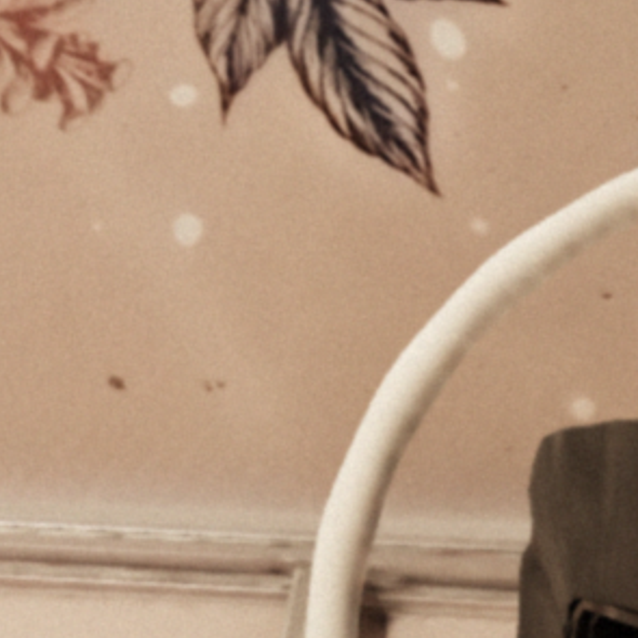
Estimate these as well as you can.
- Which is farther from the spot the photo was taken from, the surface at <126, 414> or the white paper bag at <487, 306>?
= surface at <126, 414>
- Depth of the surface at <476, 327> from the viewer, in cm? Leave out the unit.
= 8.6
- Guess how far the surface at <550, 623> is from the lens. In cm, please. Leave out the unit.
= 7.9
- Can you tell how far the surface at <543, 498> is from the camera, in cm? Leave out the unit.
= 8.1
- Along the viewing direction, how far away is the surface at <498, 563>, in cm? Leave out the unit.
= 67.8
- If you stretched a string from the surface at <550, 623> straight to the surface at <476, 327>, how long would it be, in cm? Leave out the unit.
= 2.0
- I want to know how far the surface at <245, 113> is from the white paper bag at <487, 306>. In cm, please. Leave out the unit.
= 55.1
